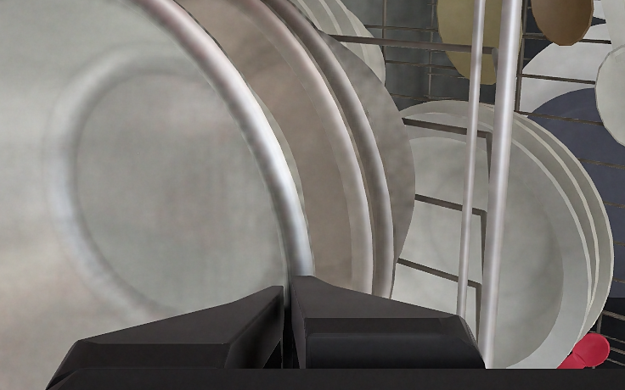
Operator: How much distance separates the camera from the wire dish rack near 501,130? Roughly is fine.
Robot: around 14 centimetres
Operator: please estimate depth for point 197,293
Roughly is fine.
Robot: around 22 centimetres
Operator: Is point 443,165 in excess of 100 centimetres from the lens?
Robot: no
Operator: How much distance separates the camera from point 212,199? Roughly is fine.
Robot: around 21 centimetres
Operator: Which object has the greater depth, point 544,244 or point 123,122?
Robot: point 544,244
Operator: Estimate the distance that separates the wire dish rack near 501,130 and point 302,312. Roughly is fine.
Robot: around 7 centimetres
